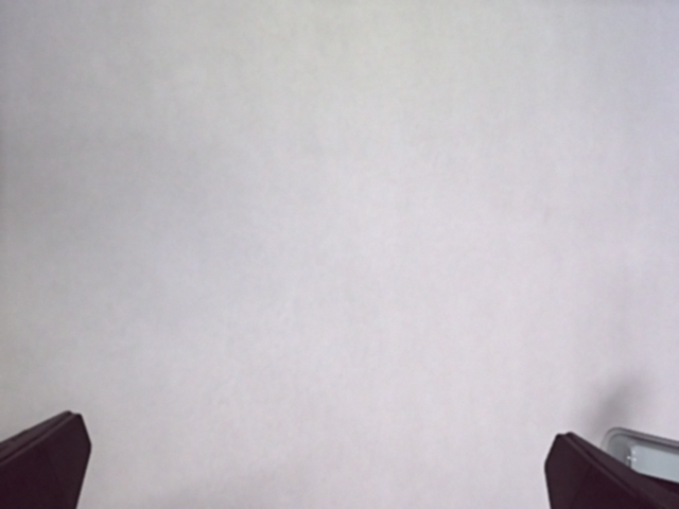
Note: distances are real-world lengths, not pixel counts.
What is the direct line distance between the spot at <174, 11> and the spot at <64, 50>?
roughly 34 millimetres
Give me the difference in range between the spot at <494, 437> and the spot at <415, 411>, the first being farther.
I'd say 62 millimetres.
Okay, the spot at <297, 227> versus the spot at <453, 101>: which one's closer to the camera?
The spot at <297, 227> is the nearer one.
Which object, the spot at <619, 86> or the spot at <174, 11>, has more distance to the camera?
The spot at <619, 86> lies farther out.
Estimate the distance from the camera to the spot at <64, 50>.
I'd estimate 175 millimetres.
